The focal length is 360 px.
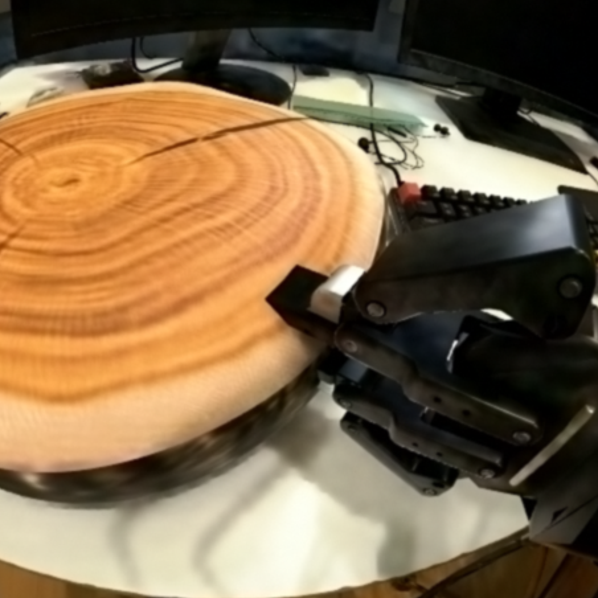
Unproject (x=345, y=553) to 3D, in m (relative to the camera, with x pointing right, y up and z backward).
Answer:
(0.027, -0.127, -0.151)

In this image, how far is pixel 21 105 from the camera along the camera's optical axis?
14.46 inches

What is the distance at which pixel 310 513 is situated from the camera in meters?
0.162

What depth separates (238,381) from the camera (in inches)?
4.40

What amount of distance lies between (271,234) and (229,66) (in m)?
0.501

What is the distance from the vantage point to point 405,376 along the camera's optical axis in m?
0.100

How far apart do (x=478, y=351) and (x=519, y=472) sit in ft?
0.180

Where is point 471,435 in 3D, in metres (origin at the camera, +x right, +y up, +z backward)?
(0.056, -0.046, -0.105)

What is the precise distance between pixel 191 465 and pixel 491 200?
32.2 centimetres

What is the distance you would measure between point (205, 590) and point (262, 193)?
18.8 centimetres

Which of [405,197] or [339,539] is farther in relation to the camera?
[405,197]

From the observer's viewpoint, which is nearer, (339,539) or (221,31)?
(339,539)

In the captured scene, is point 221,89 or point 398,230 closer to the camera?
point 398,230

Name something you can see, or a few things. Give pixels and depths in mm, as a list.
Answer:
- translucent plastic bag (400, 119): 463 mm

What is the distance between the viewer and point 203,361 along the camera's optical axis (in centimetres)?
10.9

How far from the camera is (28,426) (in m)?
0.085

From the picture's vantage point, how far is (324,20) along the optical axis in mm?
433

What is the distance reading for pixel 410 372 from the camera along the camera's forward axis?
96mm
